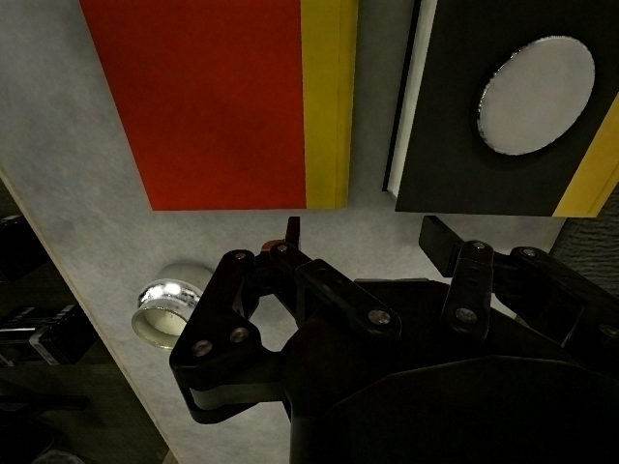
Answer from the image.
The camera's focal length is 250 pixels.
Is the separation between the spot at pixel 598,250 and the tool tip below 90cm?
yes
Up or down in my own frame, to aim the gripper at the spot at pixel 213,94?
up
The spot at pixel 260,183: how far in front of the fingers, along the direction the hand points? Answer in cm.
roughly 3.6cm
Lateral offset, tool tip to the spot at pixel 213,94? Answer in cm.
9.7cm left
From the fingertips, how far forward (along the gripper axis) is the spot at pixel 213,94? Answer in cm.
roughly 3.5cm
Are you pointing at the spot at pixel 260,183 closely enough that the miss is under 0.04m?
no
